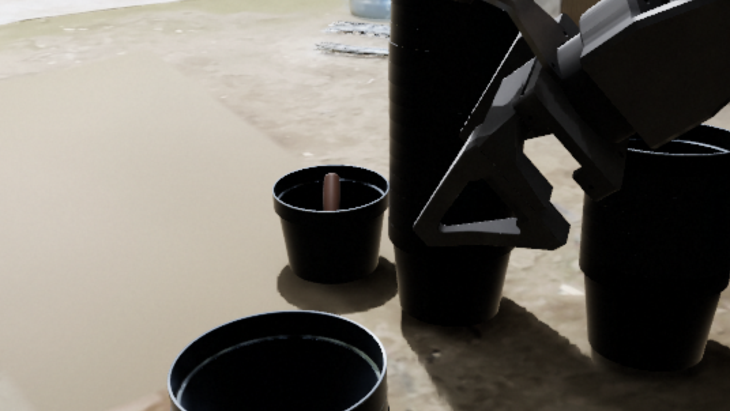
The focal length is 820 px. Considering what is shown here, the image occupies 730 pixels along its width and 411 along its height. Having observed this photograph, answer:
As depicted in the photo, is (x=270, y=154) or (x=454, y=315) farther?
(x=270, y=154)

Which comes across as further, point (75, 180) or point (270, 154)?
point (270, 154)

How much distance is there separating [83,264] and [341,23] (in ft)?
4.398

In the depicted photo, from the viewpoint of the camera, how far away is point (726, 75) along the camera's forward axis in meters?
0.354

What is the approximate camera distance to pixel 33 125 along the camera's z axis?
5.063 ft

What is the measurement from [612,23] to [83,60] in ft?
5.934

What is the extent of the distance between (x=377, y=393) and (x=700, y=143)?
1.625 ft

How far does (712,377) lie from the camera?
816 millimetres

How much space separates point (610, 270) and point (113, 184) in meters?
0.806

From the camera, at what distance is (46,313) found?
942 millimetres

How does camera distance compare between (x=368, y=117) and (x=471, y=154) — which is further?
(x=368, y=117)

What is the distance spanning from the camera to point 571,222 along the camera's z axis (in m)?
1.129

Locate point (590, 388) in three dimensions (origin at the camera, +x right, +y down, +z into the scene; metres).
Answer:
(0.218, 0.177, 0.804)

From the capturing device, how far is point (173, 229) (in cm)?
113.3

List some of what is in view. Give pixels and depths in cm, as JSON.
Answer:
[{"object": "black pot", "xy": [350, 234], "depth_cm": 95.6}]

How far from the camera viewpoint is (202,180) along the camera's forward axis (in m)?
1.288

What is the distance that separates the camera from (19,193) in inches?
49.36

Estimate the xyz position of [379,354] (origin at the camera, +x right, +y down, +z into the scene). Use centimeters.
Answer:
(1.0, 10.1, 55.9)
